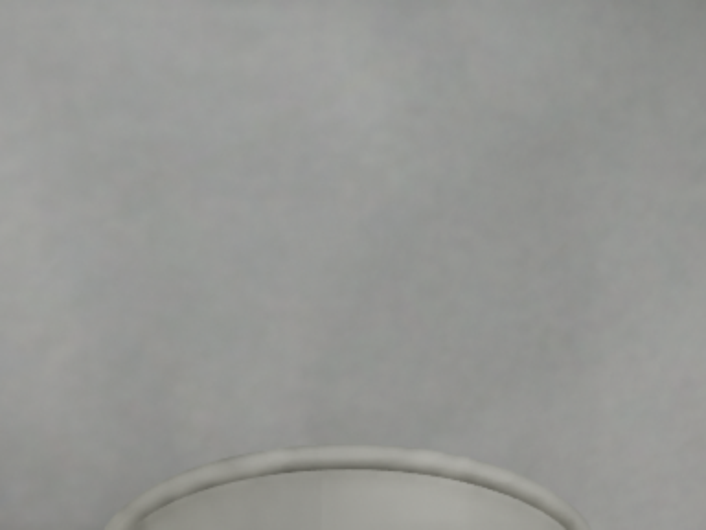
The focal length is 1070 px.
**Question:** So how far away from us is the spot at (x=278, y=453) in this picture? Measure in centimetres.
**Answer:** 14.1

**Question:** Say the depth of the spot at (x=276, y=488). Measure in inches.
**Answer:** 5.5

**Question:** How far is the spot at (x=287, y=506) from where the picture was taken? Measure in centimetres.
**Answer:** 13.9

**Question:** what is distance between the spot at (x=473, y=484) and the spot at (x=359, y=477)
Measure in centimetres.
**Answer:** 1.6

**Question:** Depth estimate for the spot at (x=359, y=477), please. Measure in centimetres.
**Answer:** 14.0

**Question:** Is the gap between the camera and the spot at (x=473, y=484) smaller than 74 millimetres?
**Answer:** no

